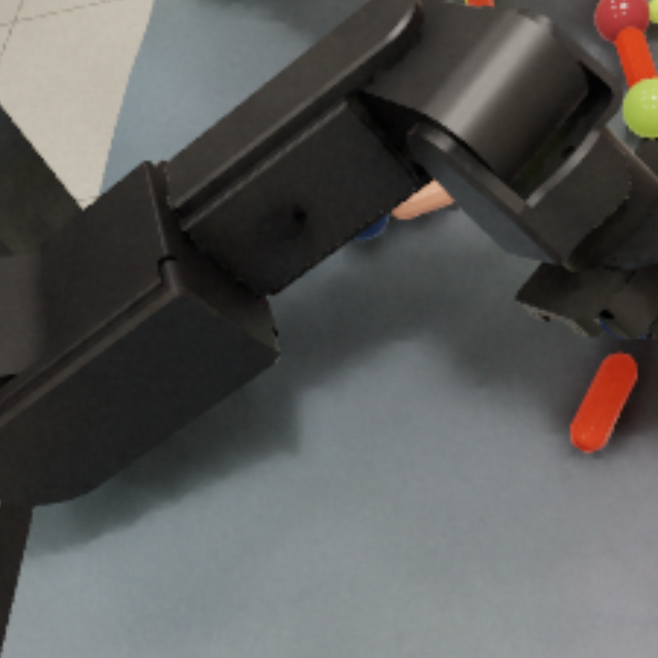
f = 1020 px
Along the viewing direction, how far away is the red stick at [609, 384] in inches? Use a full sentence.
=> Measured from the camera, the red stick at [609, 384] is 20.4 inches away.
Please determine how far apart the red stick at [609, 384] and the surface at [636, 229] are. Report lengths in inches. Use a full sentence.
=> The straight-line distance between the red stick at [609, 384] and the surface at [636, 229] is 4.3 inches.
Is the surface at [636, 229] in excess of 8 inches from the lens?
=> yes
From the camera, how far is the surface at [109, 200] in inches? Use a full sentence.
=> From the lens, the surface at [109, 200] is about 20.2 inches away.
